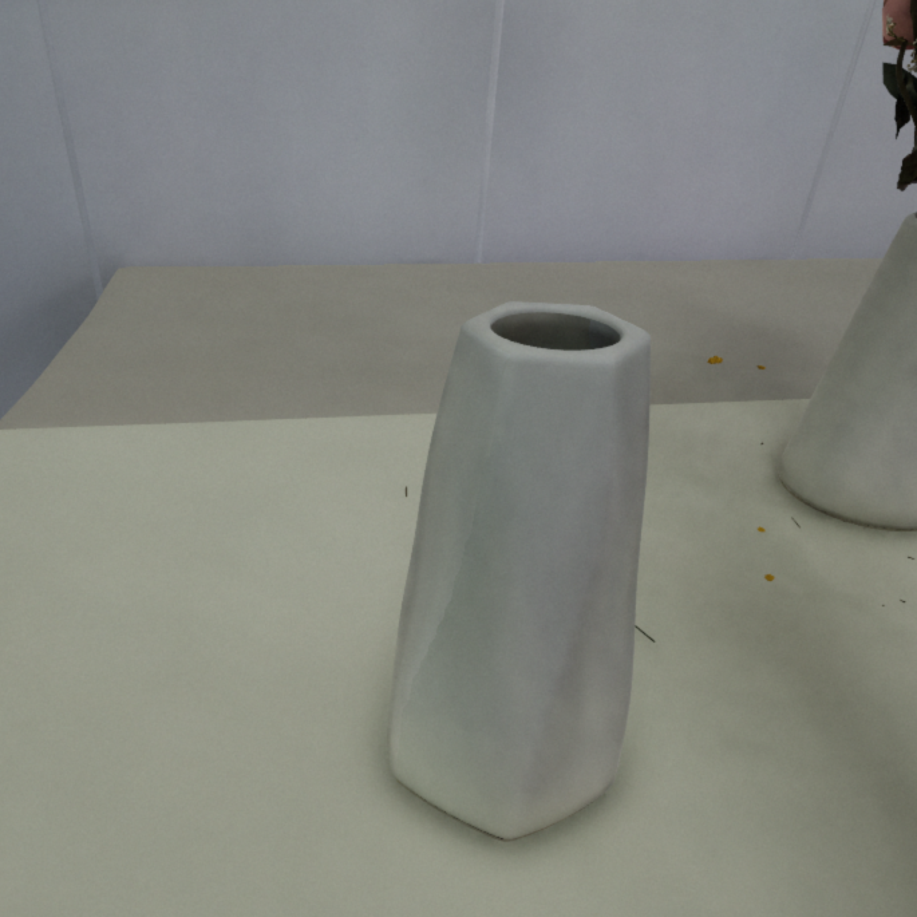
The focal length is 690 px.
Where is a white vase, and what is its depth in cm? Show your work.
Location: (526, 748)
Edges: (494, 839), (554, 303)
Size in pixels = √((554 - 494)² + (839 - 303)²) = 539 px
Real size ≈ 15.0 cm
Depth = focal length × real size / size in pixels = 690 × 15.0 / 539 = 19.2 cm
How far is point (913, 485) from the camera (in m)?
0.335
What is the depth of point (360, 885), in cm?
19.6
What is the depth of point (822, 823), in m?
0.215
